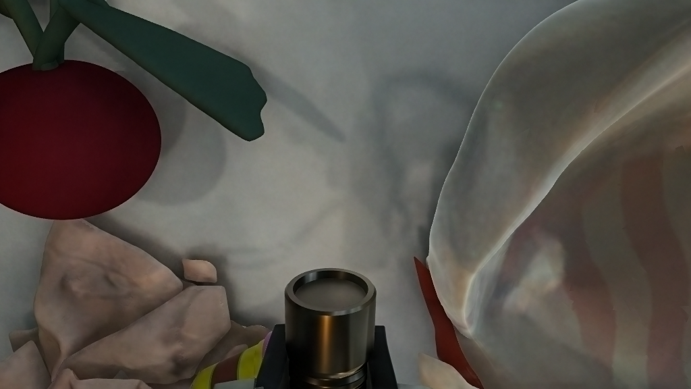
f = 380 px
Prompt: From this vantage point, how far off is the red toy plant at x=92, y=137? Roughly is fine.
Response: Approximately 0.15m

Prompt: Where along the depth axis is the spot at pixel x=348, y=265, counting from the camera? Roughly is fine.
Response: Approximately 0.22m

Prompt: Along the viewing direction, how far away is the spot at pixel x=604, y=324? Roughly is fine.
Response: Approximately 0.21m

